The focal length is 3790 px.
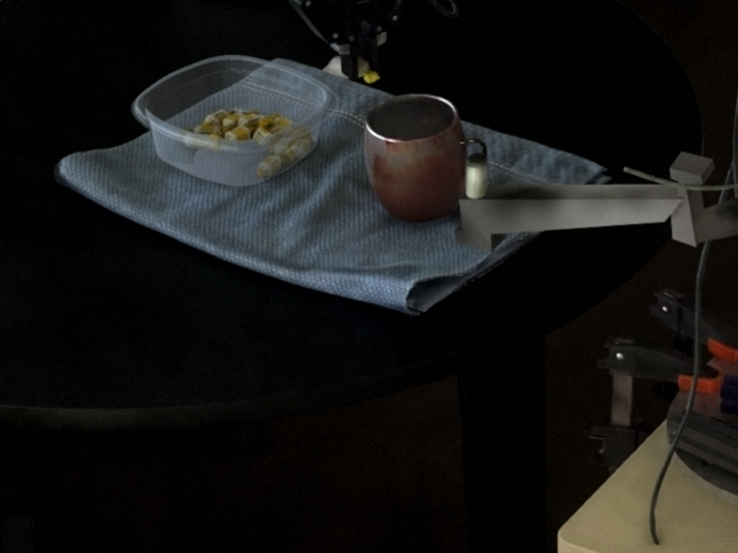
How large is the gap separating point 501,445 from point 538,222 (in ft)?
2.655

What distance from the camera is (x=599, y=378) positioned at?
4713 millimetres

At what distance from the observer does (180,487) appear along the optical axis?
4.518 metres

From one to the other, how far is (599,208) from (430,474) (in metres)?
1.883

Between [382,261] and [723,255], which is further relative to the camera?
[723,255]

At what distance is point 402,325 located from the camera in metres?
3.368

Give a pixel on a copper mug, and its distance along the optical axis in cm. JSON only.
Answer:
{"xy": [416, 127], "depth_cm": 354.7}

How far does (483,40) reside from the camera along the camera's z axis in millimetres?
3859

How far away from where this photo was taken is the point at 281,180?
359.1 cm

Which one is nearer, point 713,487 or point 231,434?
point 713,487

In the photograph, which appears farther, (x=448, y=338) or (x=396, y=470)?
(x=396, y=470)

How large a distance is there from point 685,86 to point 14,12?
715 mm

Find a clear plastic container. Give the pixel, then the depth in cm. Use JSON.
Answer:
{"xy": [176, 96], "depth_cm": 366.5}

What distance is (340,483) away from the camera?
4.517 m

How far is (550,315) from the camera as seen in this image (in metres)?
3.381

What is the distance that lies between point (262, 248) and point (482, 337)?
25.2 cm

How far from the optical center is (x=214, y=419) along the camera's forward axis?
327.0 centimetres

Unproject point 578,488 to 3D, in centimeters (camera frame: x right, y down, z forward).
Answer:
(24.8, 25.2, 449.7)

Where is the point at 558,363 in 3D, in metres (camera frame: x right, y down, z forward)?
(0.237, 0.109, 4.746)
